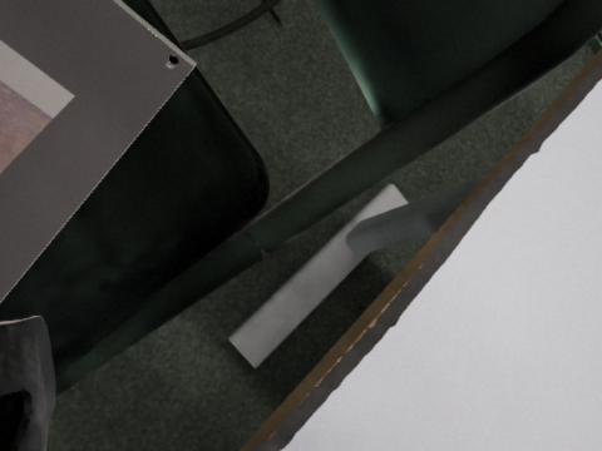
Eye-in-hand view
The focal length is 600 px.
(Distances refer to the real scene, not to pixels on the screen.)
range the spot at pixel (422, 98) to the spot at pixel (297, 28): 76.0 cm
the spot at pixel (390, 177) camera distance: 102.3 cm
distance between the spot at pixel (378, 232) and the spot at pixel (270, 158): 21.8 cm
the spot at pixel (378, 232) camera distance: 84.7 cm
